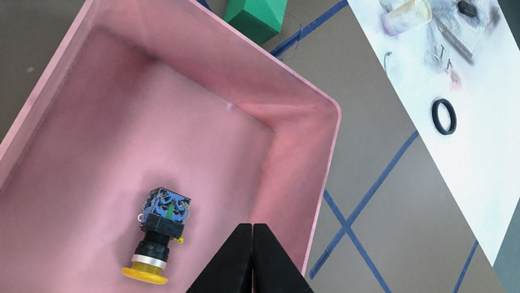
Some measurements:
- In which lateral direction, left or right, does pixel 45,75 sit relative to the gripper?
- Left.
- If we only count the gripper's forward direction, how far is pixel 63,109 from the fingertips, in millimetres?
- About 216 mm.
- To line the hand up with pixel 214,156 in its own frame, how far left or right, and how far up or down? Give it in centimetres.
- Left: 4.6 cm, down: 10.4 cm.
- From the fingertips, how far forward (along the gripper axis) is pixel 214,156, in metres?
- About 0.266 m.
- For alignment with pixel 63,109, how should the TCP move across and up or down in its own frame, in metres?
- Left: 0.166 m, down: 0.034 m.
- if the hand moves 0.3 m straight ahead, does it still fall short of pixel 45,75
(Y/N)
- N.
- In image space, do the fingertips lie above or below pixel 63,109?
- Below.
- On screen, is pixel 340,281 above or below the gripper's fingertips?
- Below.
